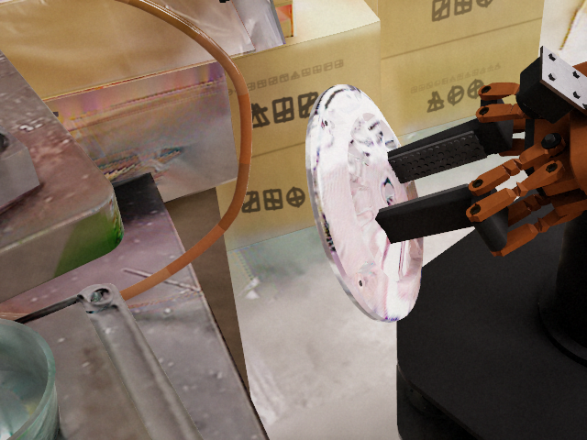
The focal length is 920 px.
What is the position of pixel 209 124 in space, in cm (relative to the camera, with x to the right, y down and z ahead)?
(-9.8, -11.1, 107.5)

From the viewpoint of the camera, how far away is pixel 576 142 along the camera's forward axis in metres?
0.444

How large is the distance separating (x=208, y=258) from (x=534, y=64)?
82.3cm

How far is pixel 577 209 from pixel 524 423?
0.665 metres

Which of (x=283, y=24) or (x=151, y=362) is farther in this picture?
(x=283, y=24)

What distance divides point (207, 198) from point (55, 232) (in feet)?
2.321

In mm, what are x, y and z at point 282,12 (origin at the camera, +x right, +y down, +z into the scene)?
(-20, -367, 1631)

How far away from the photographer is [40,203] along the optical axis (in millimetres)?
478

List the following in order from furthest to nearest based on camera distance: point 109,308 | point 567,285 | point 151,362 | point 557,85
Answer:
point 567,285, point 109,308, point 151,362, point 557,85

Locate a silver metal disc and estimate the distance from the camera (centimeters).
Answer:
[359, 143], 51.9 centimeters

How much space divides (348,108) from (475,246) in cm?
80.9

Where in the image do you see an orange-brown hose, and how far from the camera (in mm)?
[243, 175], 806 mm

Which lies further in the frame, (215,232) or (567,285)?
(567,285)

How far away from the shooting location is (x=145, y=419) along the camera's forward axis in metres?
0.698

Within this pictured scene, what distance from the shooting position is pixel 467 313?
3.923ft

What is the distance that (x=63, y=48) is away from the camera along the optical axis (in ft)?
2.887

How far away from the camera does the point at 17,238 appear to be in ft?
1.505

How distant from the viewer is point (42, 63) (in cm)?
87.1

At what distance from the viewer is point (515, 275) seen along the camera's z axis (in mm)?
1239
